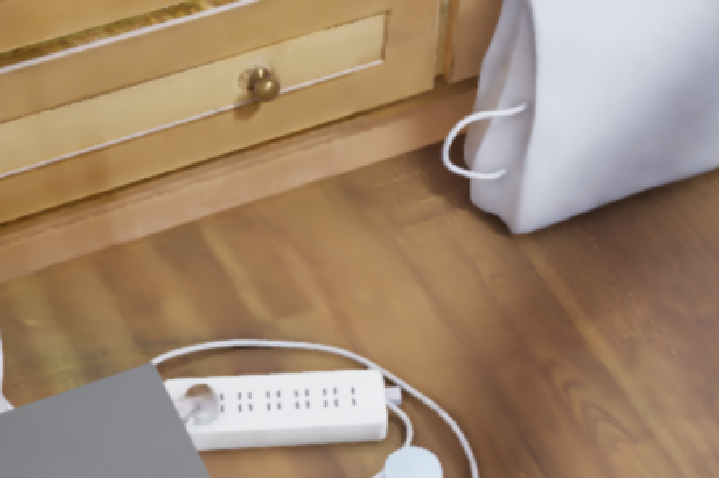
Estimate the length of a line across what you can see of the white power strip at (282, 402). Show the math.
True size: about 7.0 cm
Opposite edges: (281, 374), (284, 445)
Size in the image = sqrt((284 - 281)^2 + (445 - 374)^2) = 71 px
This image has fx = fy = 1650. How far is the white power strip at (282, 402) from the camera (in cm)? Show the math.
Distance = focal length * true size / size in the image = 1650 * 7.0 / 71 = 162.7 cm
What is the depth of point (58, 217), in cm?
162.1
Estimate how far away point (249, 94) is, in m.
1.605
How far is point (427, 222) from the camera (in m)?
1.752
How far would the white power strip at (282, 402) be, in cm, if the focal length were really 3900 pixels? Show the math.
Distance = focal length * true size / size in the image = 3900 * 7.0 / 71 = 384.5 cm
